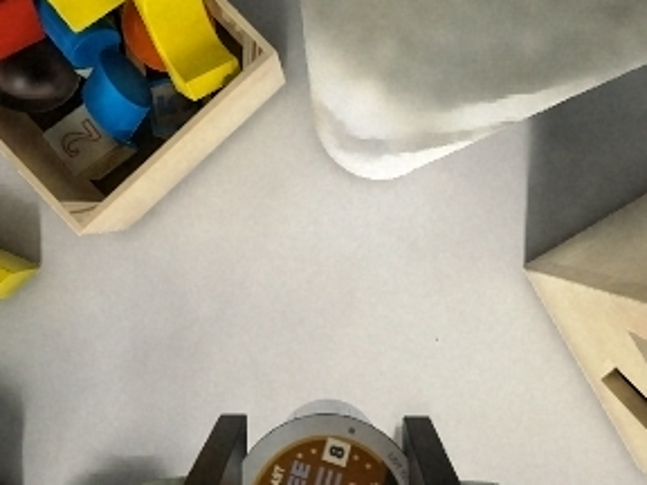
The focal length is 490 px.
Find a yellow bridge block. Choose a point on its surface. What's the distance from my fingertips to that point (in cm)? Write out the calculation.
Where the fingertips would meet: at (326, 449), depth ≈ 13.0 cm
Yellow bridge block: at (185, 19), depth ≈ 24.4 cm
Ahead = object depth − fingertip depth = 24.4 − 13.0 = 11.4 cm
Right of the fingertips ≈ -7.1 cm
Down from the fingertips ≈ -15.3 cm
Straight-line distance = √(ahead² + right² + down²) = √(11.4² + (-7.1)² + (-15.3)²) = 20.4 cm
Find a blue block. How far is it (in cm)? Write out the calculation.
Pixel: (126, 90)
Edges: (96, 123), (135, 65)
Apparent span = √((135 − 96)² + (123 − 65)²) = 70 px
True span ≈ 3.7 cm
Depth = focal length × true span ÷ apparent span = 490 × 3.7 ÷ 70 = 25.9 cm
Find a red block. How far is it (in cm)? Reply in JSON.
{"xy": [5, 23], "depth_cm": 22.8}
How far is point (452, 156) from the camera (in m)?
0.302
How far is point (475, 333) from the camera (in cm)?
29.7
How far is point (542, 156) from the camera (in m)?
0.303
